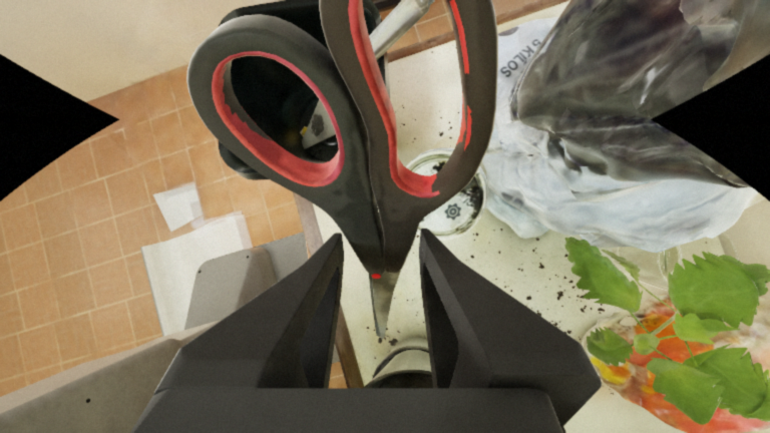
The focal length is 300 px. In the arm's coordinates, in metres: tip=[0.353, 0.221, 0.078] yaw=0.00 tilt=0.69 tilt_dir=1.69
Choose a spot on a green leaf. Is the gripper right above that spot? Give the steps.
Green leaf: pixel (604, 351)
Going straight down, the gripper lands at: (382, 241)
Error right in the picture ≈ 0.174 m
Error up in the picture ≈ -0.096 m
Picture right, in the arm's axes = (cos(yaw), sin(yaw)) = (cos(0.00), sin(0.00)) = (1.000, 0.000)
Picture up, in the arm's axes = (-sin(yaw), cos(yaw)) = (0.000, 1.000)
Move = error right × picture right + error up × picture up = 0.174 × (1.000, 0.000) + (-0.096) × (0.000, 1.000) = (0.174, -0.096) m
Goal = tip + move = (0.353, 0.221) + (0.174, -0.096) = (0.527, 0.125) m
Length of the move = √(0.174² + (-0.096)²) = 0.199 m
Lined up (within 0.02 m)? 0.199 ≥ 0.02, so no
